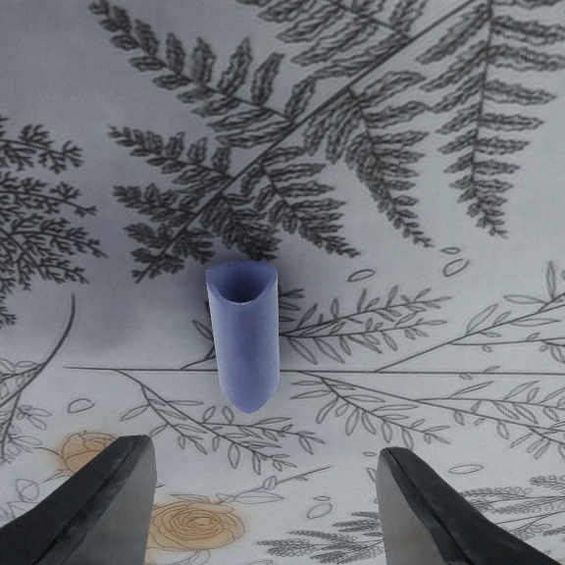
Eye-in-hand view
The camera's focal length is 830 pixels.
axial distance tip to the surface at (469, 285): 2.7 centimeters
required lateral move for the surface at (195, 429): left
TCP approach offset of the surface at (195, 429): 2.7 centimeters
